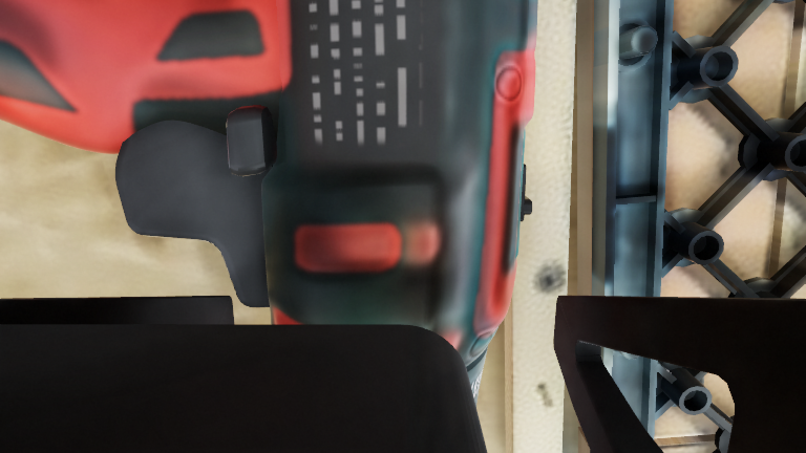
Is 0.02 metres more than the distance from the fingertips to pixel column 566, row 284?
no
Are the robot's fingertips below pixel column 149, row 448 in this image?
No.
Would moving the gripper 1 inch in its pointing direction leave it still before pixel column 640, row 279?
no
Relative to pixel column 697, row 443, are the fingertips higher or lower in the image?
The fingertips are higher in the image.
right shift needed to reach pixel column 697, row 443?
yes
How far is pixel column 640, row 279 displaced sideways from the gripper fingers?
7 centimetres right, approximately.
